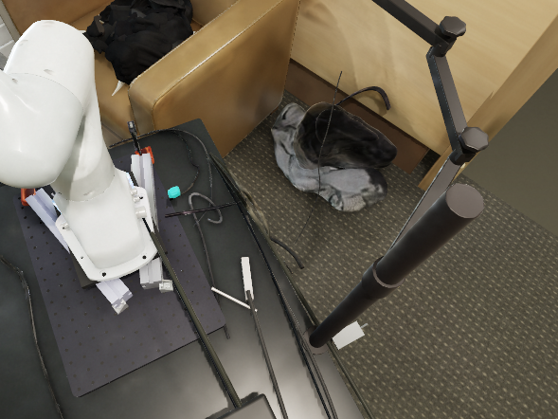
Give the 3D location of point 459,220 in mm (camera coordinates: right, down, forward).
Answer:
(141, 9, 351)

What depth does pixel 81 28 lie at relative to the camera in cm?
158.0

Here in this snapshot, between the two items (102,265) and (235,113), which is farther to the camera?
(235,113)

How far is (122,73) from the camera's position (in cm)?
138.9

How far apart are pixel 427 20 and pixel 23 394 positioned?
924 mm

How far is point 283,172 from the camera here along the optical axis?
1866 millimetres

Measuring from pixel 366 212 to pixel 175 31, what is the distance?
1019 millimetres

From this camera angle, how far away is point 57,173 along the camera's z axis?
56.4cm

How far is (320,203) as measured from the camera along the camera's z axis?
1863 millimetres

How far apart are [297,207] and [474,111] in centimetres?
74.4

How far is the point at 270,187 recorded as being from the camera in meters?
1.87

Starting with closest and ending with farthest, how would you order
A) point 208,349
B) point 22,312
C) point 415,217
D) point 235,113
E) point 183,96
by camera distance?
point 415,217
point 208,349
point 22,312
point 183,96
point 235,113

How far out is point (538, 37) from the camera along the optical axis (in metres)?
1.21

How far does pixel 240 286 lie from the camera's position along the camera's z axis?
92.2 cm

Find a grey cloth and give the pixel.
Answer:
(354,187)

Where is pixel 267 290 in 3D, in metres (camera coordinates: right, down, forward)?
(-0.024, 0.170, 0.925)

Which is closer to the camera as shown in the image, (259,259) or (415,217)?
(415,217)

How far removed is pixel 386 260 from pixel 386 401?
1.26 m
